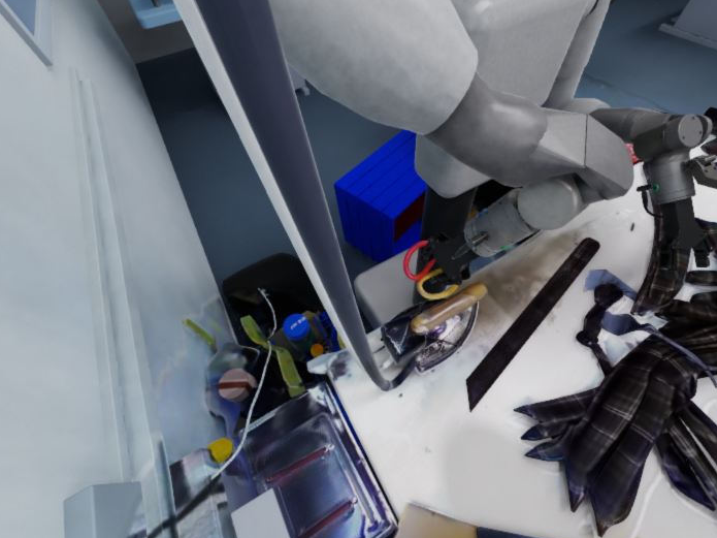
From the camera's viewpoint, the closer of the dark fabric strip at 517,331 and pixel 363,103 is pixel 363,103.
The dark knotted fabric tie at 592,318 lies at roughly 0.65 metres from the camera.
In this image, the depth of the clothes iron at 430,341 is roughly 0.64 metres.
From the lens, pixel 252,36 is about 0.08 metres away.
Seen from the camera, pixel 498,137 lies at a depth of 0.24 metres.
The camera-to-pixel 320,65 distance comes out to 0.20 metres.
